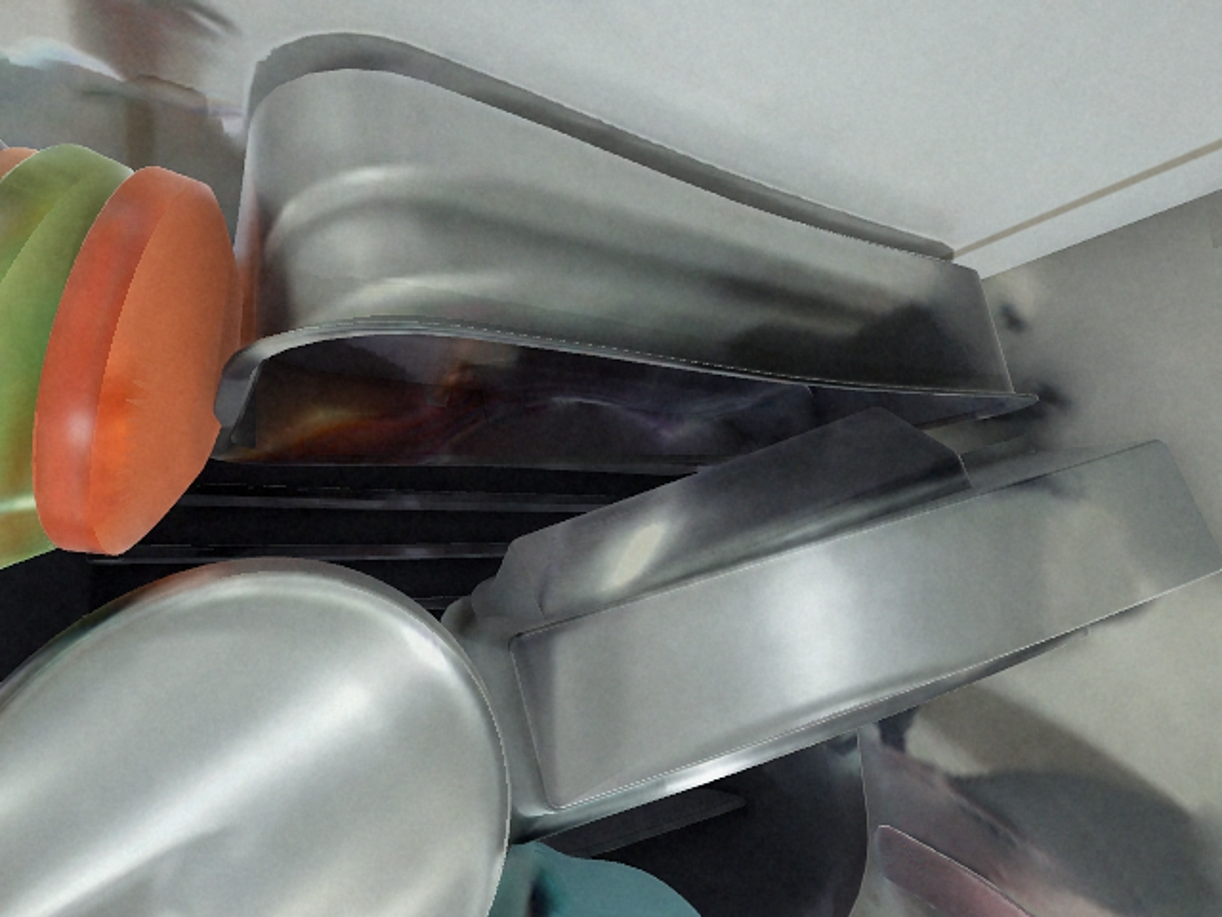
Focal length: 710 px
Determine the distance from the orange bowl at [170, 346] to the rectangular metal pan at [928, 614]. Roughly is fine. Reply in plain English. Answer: Looks like 23 centimeters.
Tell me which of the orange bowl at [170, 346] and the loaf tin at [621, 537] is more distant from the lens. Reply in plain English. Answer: the loaf tin
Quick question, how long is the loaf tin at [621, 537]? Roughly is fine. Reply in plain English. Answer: It comes to about 19 centimeters.
